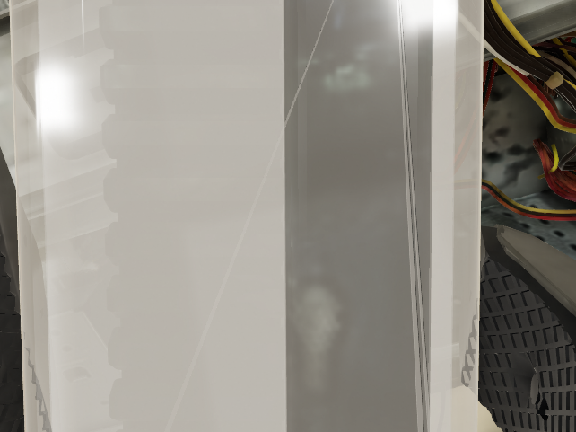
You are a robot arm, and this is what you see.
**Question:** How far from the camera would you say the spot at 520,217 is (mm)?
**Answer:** About 346 millimetres

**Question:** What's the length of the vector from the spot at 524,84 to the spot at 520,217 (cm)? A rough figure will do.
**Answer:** About 19 centimetres

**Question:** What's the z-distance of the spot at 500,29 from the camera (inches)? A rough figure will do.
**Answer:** About 6 inches

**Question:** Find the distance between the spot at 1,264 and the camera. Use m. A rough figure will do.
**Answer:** About 0.06 metres

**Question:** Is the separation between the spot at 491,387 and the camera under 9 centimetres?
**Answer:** Yes

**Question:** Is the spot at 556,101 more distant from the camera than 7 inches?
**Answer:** Yes

